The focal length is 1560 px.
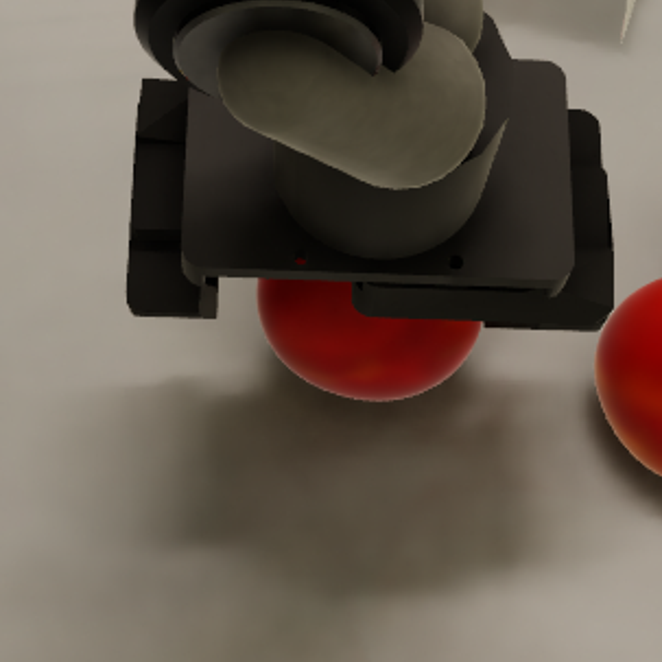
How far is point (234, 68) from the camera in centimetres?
30.1

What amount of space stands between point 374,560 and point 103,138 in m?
0.216

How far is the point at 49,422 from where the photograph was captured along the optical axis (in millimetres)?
520

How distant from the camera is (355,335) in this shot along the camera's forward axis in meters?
0.486

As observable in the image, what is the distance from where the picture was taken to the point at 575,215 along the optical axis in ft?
1.431

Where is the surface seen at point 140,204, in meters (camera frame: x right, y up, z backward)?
(-0.052, 0.035, -0.430)

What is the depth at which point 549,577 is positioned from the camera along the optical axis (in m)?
0.488

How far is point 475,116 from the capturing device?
351mm

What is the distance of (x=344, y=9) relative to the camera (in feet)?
0.973

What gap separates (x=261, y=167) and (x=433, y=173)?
0.232 ft

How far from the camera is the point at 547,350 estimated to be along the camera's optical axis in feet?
1.798

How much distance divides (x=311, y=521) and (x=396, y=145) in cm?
19.4

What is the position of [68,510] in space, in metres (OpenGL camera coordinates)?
(-0.084, -0.057, -0.498)

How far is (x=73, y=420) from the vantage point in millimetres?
521

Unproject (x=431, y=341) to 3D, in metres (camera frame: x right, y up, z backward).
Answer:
(0.031, -0.003, -0.491)
